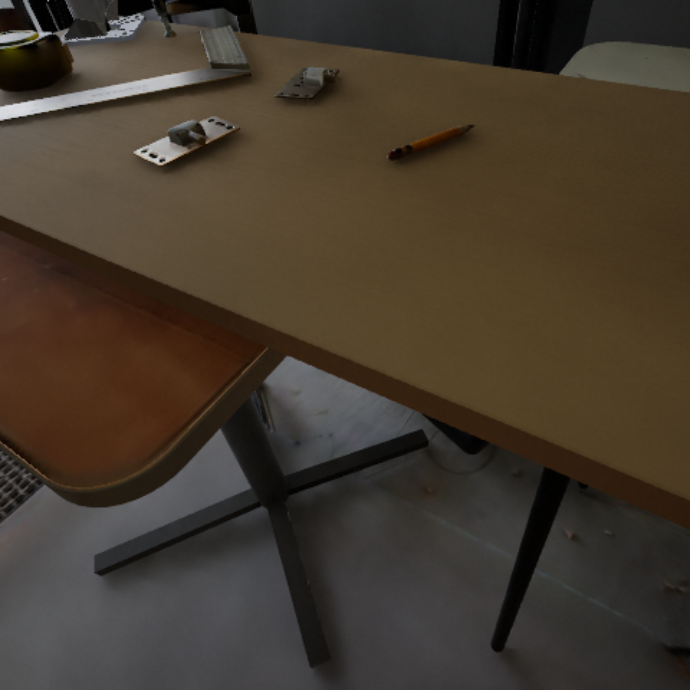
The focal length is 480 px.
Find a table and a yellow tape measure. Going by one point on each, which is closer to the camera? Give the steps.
Table: at (99, 374), depth ≈ 25.2 cm
Yellow tape measure: at (35, 62), depth ≈ 47.7 cm
Comparison: 25.2 < 47.7
Answer: table
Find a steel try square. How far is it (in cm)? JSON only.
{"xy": [220, 40], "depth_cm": 53.8}
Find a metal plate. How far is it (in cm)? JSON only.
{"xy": [181, 145], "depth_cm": 37.7}
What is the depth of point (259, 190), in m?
0.336
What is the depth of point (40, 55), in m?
0.480
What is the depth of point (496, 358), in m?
0.222
